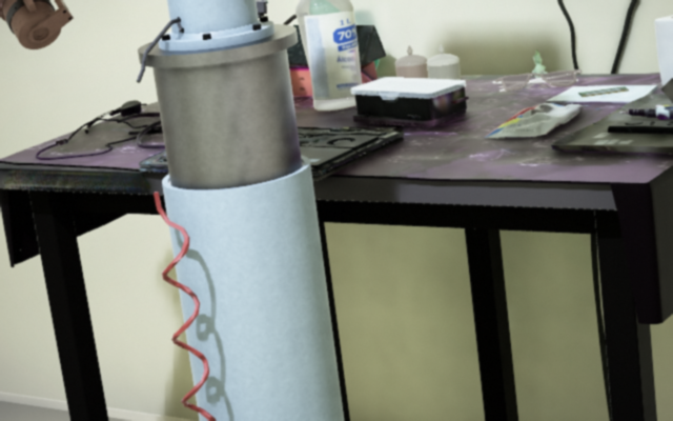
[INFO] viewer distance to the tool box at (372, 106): 2.3 m
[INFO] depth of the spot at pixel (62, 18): 2.2 m
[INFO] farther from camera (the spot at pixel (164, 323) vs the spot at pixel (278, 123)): the spot at pixel (164, 323)
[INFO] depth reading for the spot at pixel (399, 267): 2.8 m
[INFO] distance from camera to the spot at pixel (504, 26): 2.6 m
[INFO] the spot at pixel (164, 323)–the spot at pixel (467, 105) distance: 1.1 m
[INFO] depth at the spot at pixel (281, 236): 1.8 m
